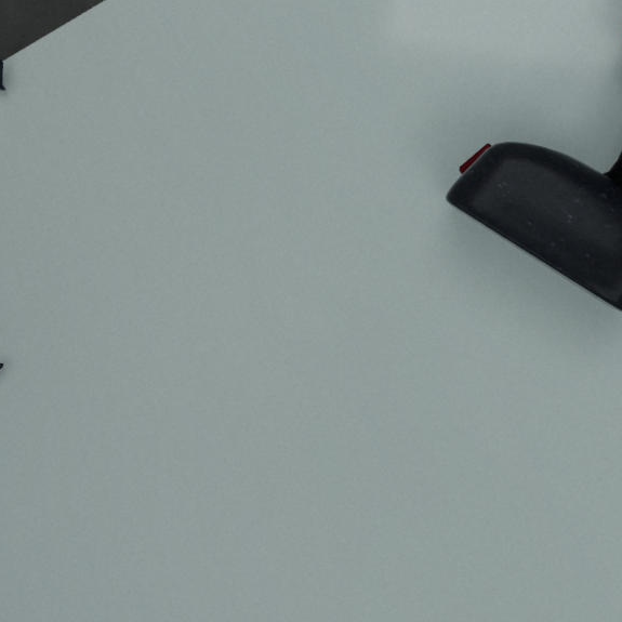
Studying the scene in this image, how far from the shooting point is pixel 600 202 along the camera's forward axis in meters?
0.397

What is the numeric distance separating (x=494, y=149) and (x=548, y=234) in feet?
0.161

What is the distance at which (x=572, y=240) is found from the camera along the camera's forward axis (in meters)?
0.399

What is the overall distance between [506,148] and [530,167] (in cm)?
1.5

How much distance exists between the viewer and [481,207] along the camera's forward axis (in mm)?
407

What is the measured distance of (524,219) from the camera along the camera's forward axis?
40.2cm

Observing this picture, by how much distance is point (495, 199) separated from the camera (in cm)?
40.5

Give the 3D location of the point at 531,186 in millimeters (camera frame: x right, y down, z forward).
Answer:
(105, -60, 401)

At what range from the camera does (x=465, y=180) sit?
413 mm

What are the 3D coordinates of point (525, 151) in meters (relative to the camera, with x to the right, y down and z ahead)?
(0.103, -0.077, 0.405)

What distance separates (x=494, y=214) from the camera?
0.405 meters

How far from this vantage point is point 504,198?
404 millimetres

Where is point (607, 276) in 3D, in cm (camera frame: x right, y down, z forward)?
(14.0, -1.7, 39.7)

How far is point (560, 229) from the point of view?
1.310 feet

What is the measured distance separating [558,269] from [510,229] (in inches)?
1.18
